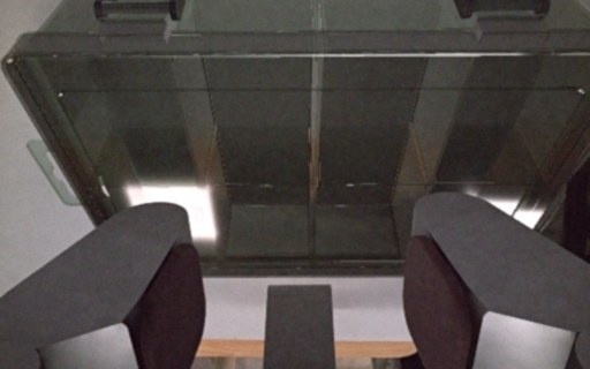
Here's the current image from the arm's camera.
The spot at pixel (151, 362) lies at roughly 8.6 cm from the camera.
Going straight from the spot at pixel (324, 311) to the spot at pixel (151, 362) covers 13.8 cm.
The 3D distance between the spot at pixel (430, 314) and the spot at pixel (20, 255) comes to 29.8 cm.
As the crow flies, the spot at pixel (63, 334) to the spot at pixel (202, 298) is 4.2 cm.
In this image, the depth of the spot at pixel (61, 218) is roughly 26.8 cm.
